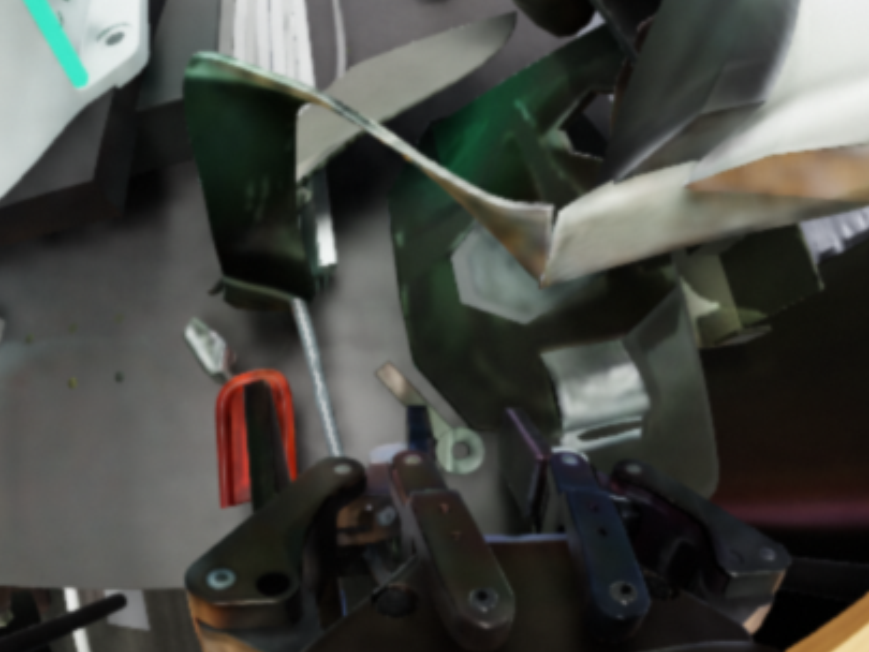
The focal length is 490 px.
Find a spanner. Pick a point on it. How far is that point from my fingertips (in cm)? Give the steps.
Where the fingertips would meet: pixel (461, 430), depth ≈ 17.4 cm
Spanner: pixel (404, 393), depth ≈ 18.7 cm
Forward = object depth - fingertip depth = 18.7 - 17.4 = 1.3 cm
Right of the fingertips ≈ -2.0 cm
Down from the fingertips ≈ -1.3 cm
Distance = √(forward² + right² + down²) = √(1.3² + (-2.0)² + (-1.3)²) = 2.7 cm
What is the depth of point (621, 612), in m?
0.069
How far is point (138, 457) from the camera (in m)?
0.184
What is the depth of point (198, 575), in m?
0.082
